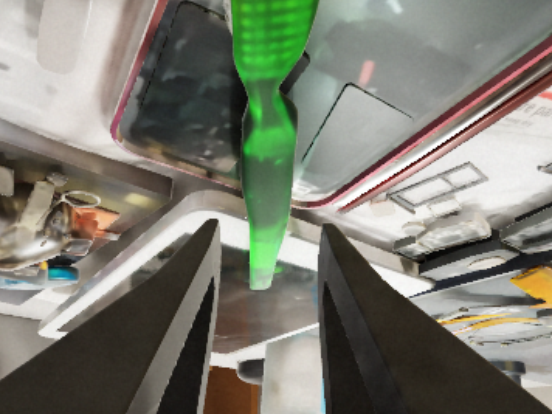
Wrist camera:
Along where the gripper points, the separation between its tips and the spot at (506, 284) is 2.2 inches.
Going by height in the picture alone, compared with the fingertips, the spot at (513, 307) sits lower.
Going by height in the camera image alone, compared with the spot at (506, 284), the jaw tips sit higher.
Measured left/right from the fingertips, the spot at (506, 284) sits 4.3 inches to the right.
